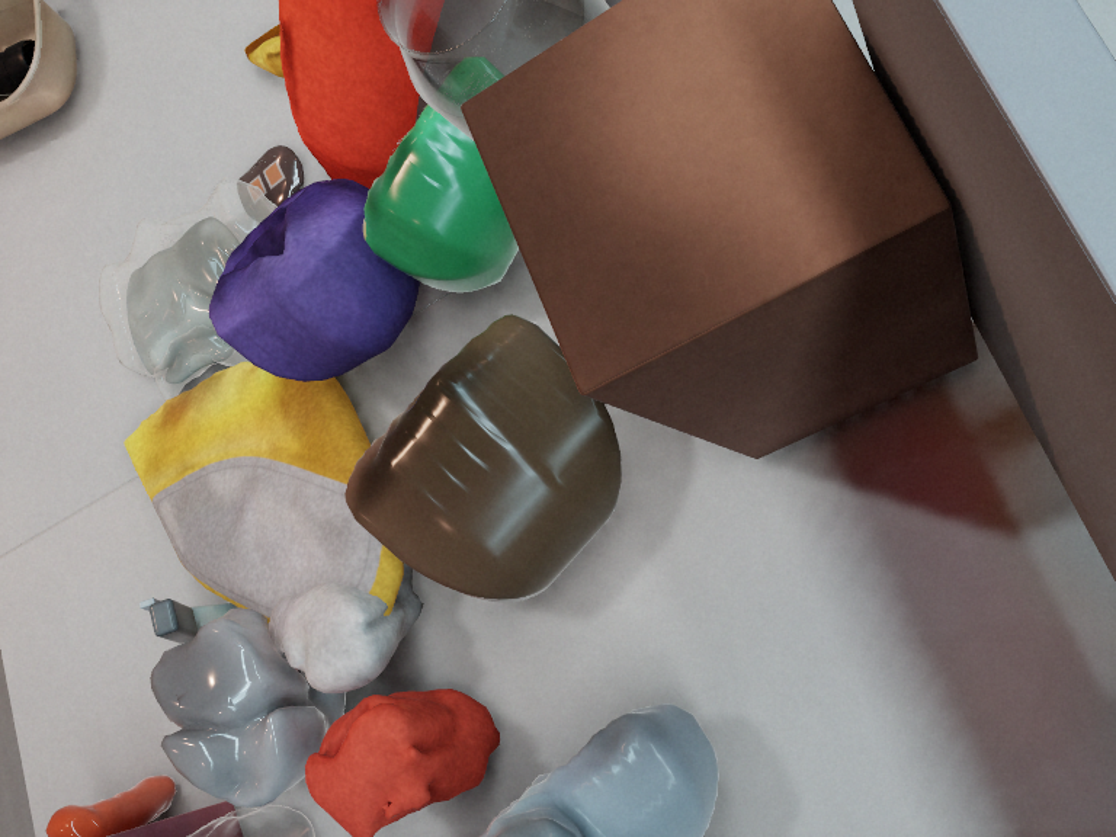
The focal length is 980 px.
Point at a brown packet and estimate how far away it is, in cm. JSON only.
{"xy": [494, 423], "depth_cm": 46.9}
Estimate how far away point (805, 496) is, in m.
0.496
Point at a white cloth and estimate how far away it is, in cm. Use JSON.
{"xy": [349, 648], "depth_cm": 50.7}
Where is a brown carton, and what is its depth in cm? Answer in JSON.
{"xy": [731, 188], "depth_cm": 29.1}
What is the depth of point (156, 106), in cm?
73.5
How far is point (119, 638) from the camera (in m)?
0.678
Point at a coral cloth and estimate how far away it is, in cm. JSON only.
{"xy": [446, 736], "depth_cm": 50.9}
